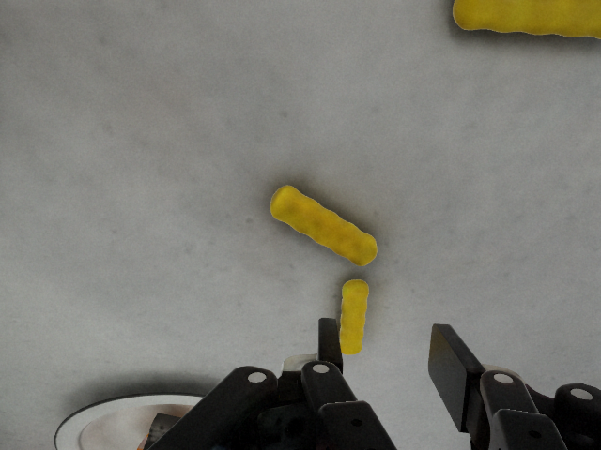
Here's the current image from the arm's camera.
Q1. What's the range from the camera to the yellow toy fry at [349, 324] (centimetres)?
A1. 21.1 centimetres or so.

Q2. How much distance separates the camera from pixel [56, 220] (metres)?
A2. 0.180 metres.

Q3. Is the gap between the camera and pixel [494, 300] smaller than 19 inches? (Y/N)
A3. Y

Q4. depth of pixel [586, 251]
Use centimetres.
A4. Pixel [586, 251] sits about 19.7 centimetres away.

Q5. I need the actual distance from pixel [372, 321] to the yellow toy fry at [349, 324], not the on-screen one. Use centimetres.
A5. About 2.2 centimetres, straight-line.

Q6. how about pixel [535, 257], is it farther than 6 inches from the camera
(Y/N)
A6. Y

